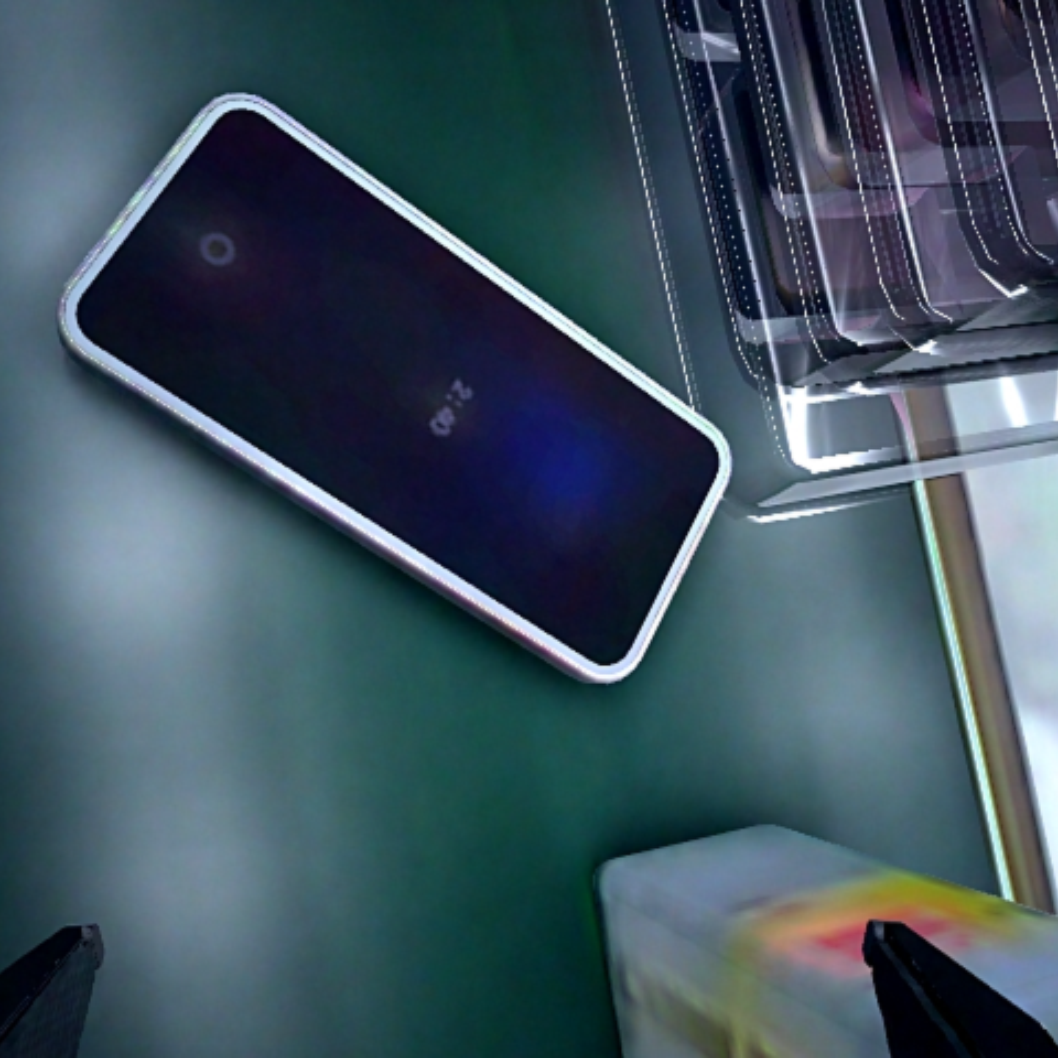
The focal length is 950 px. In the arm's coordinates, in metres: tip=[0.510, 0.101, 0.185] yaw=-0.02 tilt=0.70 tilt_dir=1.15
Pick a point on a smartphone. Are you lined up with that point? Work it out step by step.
Smartphone: pixel (329, 391)
Going straight down, the gripper lands at: (312, 792)
Error right in the image: about 0.000 m
Error up in the image: about 0.092 m
Image right, in the arm's axes = (cos(yaw), sin(yaw)) = (cos(-0.02), sin(-0.02)) = (1.000, -0.020)
Image up, in the arm's axes = (-sin(yaw), cos(yaw)) = (0.020, 1.000)
Move = error right * image right + error up * image up = 0.000 * (1.000, -0.020) + 0.092 * (0.020, 1.000) = (0.002, 0.092) m
Goal = tip + move = (0.510, 0.101) + (0.002, 0.092) = (0.512, 0.193) m
Length of the move = sqrt(0.002^2 + 0.092^2) = 0.092 m
Lined up (within 0.02 m)? 0.092 >= 0.02, so no
